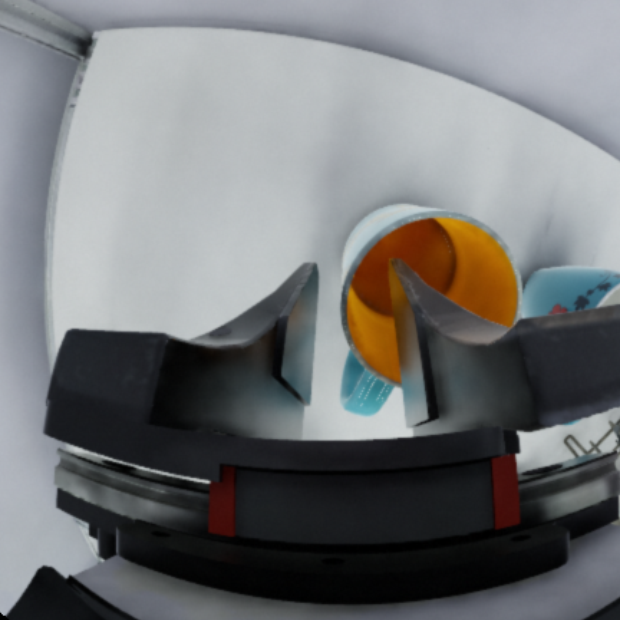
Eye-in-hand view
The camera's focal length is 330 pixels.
[INFO] gripper advance to level with the spot at pixel x=550, y=109: 0.157 meters
[INFO] TCP to the spot at pixel x=333, y=195 along tool axis: 0.098 meters
[INFO] left/right shift for the spot at pixel x=550, y=109: 0.182 meters right
